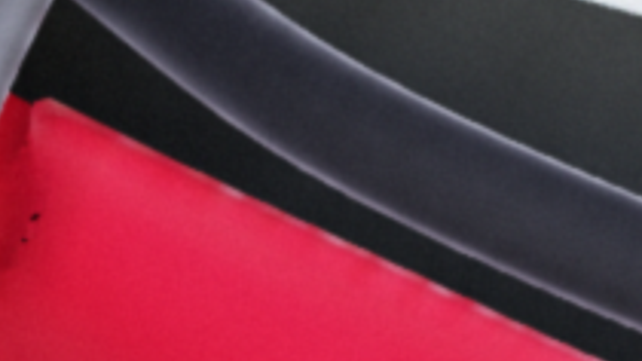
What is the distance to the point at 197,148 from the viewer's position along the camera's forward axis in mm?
551

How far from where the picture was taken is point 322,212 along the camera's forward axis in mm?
546

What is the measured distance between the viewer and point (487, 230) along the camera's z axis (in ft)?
1.65

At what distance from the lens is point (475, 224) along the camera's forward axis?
19.82 inches

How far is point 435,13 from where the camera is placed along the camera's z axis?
0.54 m

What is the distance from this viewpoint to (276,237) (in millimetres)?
505

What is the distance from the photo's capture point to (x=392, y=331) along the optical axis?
1.655ft

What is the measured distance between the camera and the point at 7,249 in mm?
553

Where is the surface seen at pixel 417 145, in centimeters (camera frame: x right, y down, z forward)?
(1.0, -0.4, 50.7)

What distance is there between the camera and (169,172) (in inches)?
20.13

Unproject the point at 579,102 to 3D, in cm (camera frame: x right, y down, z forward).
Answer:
(2.9, -0.9, 53.9)

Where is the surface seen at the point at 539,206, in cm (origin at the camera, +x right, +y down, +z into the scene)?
(2.3, 0.3, 50.0)
